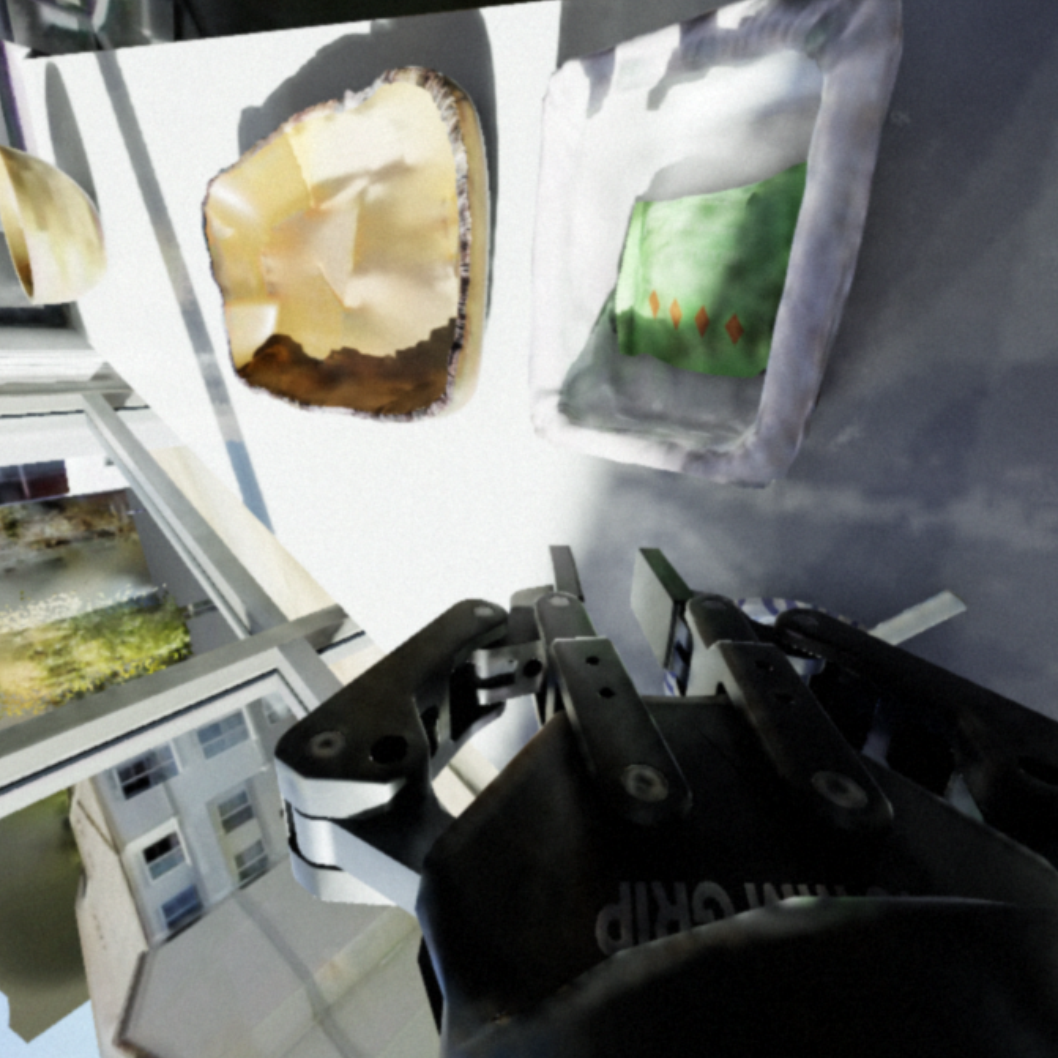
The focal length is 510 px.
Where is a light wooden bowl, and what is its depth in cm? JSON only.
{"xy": [70, 238], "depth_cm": 105.5}
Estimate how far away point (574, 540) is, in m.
0.420
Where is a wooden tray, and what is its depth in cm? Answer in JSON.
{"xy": [331, 279], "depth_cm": 54.1}
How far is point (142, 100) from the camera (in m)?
0.814
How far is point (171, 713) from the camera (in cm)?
74.0
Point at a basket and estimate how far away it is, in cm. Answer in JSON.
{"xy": [760, 51], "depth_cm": 19.5}
